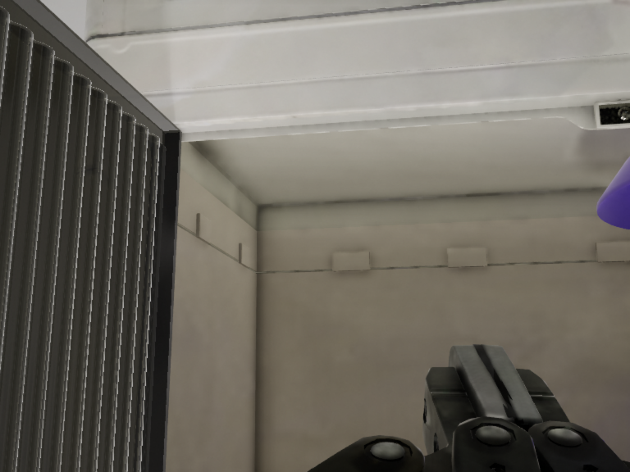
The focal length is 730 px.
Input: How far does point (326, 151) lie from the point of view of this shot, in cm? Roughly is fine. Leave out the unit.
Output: 47
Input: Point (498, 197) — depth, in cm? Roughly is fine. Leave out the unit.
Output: 57
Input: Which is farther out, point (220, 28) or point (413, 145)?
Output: point (413, 145)
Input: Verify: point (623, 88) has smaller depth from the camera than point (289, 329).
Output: Yep.
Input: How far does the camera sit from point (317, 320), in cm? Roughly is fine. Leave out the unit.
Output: 58
